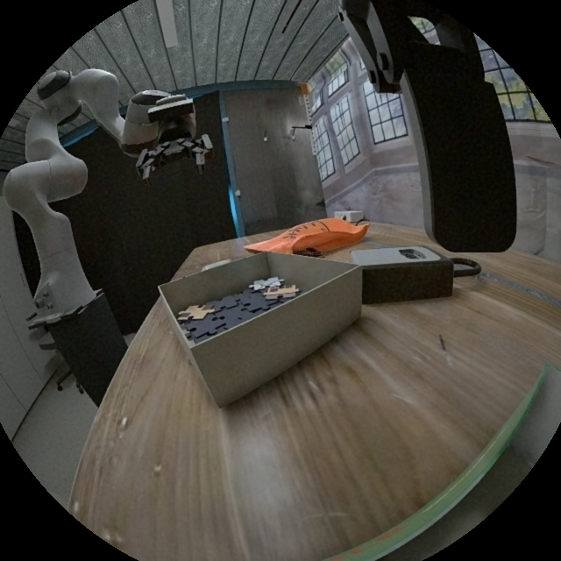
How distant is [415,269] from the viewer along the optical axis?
0.19 metres

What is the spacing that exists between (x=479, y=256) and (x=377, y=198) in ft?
1.84

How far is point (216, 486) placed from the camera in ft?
0.22

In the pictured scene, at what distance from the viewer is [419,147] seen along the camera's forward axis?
0.03 meters

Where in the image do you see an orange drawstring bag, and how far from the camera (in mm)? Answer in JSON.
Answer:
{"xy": [319, 237], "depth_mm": 430}

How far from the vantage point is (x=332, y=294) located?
16.1 centimetres

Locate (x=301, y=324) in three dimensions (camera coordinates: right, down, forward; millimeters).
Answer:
(15, 30, 146)

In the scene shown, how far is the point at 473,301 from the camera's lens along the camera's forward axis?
0.17 metres

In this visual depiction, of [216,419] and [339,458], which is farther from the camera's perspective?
[216,419]

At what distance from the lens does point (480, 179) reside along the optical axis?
2.5 cm

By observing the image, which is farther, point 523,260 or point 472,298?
point 523,260

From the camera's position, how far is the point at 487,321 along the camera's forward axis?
13.5 centimetres

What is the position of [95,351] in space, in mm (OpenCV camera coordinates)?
(-435, 168, 360)

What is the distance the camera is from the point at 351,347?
0.517 ft

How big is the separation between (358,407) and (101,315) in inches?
23.41

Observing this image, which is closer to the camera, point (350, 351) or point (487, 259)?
point (350, 351)

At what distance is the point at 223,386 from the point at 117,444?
0.09 m

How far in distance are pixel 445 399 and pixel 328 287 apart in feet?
0.37
